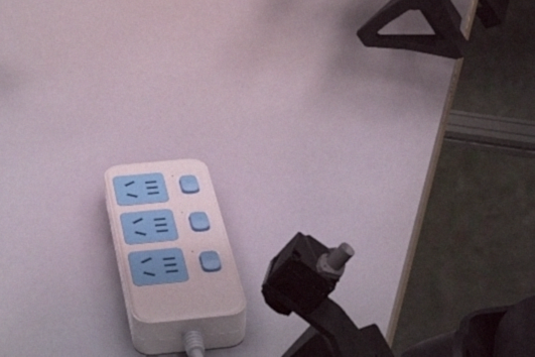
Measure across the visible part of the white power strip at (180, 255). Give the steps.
Actual span: about 7.2 cm
Edge pixels: (118, 268), (230, 246)
Span in the image = sqrt((230 - 118)^2 + (268 - 246)^2) = 114 px
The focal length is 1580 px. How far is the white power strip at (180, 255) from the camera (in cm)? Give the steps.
Depth = focal length * actual span / span in the image = 1580 * 7.2 / 114 = 99.8 cm
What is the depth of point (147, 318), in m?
0.94
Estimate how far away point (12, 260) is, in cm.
103.0
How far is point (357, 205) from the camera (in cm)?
107.5
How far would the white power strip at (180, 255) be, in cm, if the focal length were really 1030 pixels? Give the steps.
Depth = focal length * actual span / span in the image = 1030 * 7.2 / 114 = 65.1 cm
